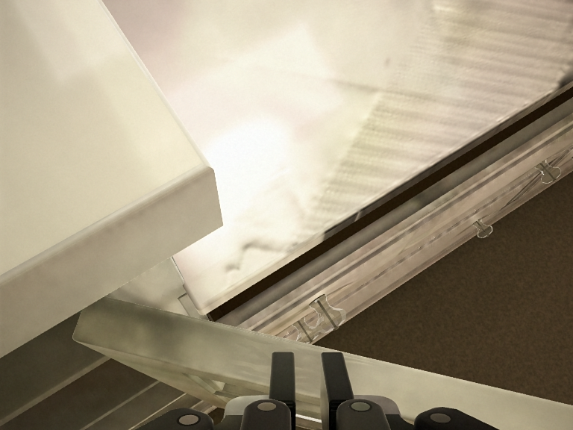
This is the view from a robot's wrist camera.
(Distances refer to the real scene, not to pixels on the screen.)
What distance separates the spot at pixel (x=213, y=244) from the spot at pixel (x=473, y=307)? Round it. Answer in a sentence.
From the spot at pixel (x=213, y=244) to the spot at pixel (x=473, y=307) it is 101 cm.
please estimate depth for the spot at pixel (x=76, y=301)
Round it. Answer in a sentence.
The distance from the camera to the spot at pixel (x=76, y=301) is 23 cm.
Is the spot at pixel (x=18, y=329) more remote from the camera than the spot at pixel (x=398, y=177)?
No.
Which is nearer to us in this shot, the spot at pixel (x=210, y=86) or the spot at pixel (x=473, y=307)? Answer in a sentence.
In this photo, of the spot at pixel (x=210, y=86) and the spot at pixel (x=473, y=307), the one closer to the camera is the spot at pixel (x=210, y=86).
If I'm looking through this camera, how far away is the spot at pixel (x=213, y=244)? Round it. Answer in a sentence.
The depth of the spot at pixel (x=213, y=244) is 41 cm.
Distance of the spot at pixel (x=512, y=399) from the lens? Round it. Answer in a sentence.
The spot at pixel (x=512, y=399) lies at roughly 28 cm from the camera.
